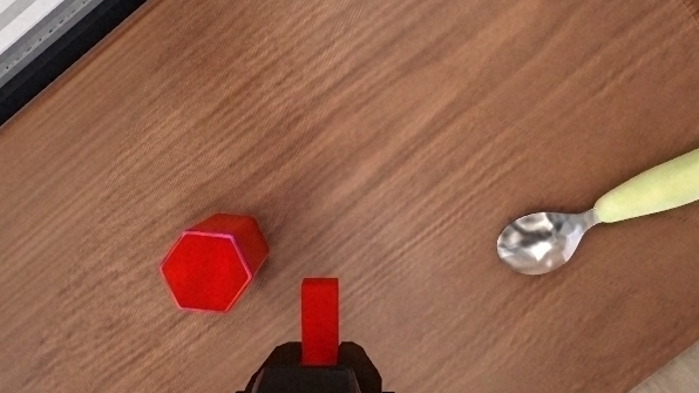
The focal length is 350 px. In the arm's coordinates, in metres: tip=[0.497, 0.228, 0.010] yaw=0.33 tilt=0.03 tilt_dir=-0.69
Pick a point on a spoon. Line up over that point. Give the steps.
Spoon: at (676, 184)
Where the gripper would land: (323, 325)
Gap right in the image ~ 0.183 m
Gap up in the image ~ 0.082 m
Image right, in the arm's axes = (cos(yaw), sin(yaw)) = (cos(0.33), sin(0.33)) = (0.946, 0.324)
Image up, in the arm's axes = (-sin(yaw), cos(yaw)) = (-0.324, 0.946)
Move = gap right * image right + gap up * image up = 0.183 * (0.946, 0.324) + 0.082 * (-0.324, 0.946) = (0.147, 0.137) m
Target = tip + move = (0.497, 0.228) + (0.147, 0.137) = (0.644, 0.365) m
Length of the move = sqrt(0.147**2 + 0.137**2) = 0.201 m
Lined up before moving (within 0.02 m)? 0.201 >= 0.02, so no
